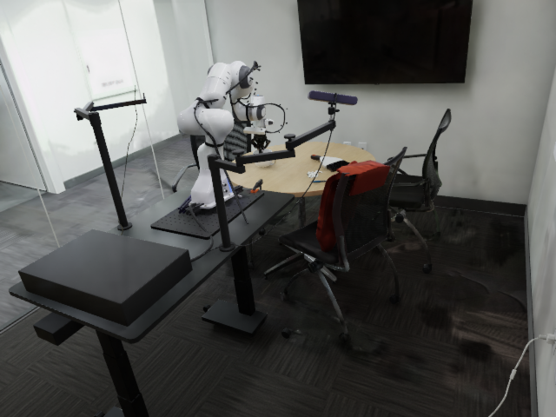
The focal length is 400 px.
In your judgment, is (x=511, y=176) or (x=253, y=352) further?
(x=511, y=176)

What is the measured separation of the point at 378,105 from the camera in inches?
128.41

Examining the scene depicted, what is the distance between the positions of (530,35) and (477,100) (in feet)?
1.636

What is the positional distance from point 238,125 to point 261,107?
0.641 meters

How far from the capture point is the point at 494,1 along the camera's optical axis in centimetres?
262.3

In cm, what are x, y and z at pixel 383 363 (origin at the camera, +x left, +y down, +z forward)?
(-51.0, 75.0, 192.2)

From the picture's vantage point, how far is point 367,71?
10.042 feet

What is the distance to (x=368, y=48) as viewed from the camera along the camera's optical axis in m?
2.971

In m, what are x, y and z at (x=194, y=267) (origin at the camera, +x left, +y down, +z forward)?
(0.290, 0.203, 1.374)

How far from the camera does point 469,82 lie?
288.7 cm

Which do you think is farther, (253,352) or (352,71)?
(352,71)

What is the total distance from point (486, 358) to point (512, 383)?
0.156 metres

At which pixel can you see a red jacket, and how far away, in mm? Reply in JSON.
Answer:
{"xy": [370, 181], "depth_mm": 1747}

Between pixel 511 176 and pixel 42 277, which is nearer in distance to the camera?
pixel 42 277

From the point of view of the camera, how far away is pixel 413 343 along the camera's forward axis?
2.021 metres

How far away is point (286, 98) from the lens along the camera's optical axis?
362.6 cm

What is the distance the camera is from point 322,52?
315.4cm

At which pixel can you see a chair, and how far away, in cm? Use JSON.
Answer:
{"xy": [360, 211], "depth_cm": 195.6}

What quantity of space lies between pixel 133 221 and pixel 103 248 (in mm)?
374
